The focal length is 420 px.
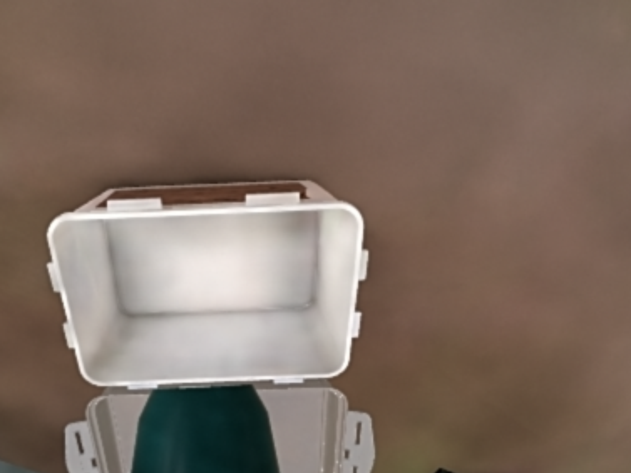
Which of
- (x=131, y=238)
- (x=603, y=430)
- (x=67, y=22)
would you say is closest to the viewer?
(x=67, y=22)

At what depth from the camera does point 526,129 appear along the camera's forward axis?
1.382 feet

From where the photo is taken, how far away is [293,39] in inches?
13.84

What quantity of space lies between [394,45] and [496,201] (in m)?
0.173

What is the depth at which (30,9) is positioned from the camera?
299 mm

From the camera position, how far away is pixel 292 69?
358mm

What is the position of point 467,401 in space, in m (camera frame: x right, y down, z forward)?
(0.168, 0.200, 0.526)

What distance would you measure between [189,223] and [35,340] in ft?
0.709

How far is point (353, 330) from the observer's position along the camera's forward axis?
1.100 feet

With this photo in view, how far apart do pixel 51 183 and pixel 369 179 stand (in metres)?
0.288

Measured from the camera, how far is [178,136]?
1.160ft

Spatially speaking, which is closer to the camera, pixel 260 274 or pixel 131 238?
pixel 131 238

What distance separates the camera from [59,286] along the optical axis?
0.878 feet

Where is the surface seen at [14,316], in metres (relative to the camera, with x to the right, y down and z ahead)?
(-0.315, 0.082, 0.370)

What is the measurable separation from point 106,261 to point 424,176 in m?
0.304

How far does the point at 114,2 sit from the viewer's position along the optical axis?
0.312 meters

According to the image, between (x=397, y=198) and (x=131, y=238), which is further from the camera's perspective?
(x=397, y=198)

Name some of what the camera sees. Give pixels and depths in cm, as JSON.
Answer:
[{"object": "teal cup", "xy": [194, 468], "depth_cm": 13.5}]
